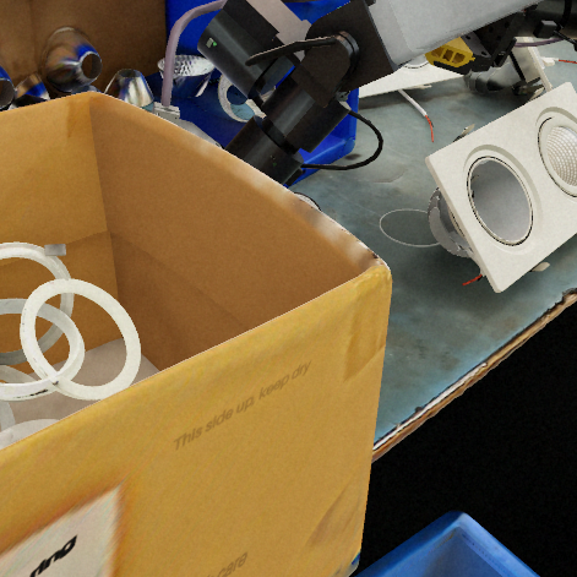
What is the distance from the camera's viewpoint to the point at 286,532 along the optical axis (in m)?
0.469

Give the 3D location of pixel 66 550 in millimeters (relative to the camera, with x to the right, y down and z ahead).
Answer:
(-94, 111, 355)

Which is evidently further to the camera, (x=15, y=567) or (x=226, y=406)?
(x=226, y=406)

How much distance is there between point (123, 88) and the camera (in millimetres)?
1057

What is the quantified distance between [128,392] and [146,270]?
0.316 meters

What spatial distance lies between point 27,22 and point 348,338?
0.705 meters

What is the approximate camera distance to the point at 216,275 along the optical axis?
577mm

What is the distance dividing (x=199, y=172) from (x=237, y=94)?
23.43 inches

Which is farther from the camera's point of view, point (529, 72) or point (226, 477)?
point (529, 72)

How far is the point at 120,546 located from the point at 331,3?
2.470 ft

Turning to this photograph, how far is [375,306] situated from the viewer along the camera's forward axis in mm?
432

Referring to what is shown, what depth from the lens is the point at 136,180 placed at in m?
0.608

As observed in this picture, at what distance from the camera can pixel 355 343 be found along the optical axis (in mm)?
434

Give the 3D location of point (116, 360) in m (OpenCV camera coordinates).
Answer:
(-0.143, 0.060, 0.702)

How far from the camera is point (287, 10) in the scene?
26.42 inches

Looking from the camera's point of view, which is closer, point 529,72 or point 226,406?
point 226,406

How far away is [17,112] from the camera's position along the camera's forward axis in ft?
1.892
